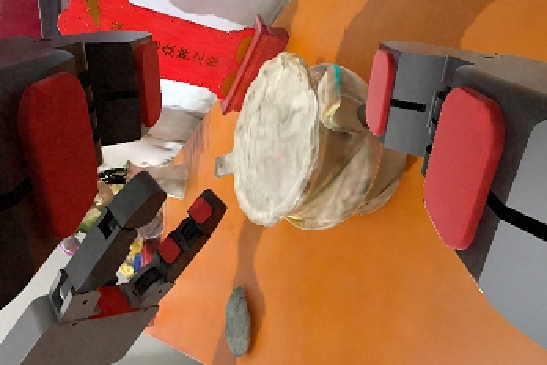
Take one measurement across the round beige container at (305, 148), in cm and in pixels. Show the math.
Real span ≈ 18.0 cm
Endpoints: (238, 117), (395, 190)
Span in the image = sqrt((395 - 238)^2 + (190 - 117)^2) = 173 px
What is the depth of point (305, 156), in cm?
26.0
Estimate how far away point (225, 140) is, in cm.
74.9
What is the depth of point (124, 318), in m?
0.462
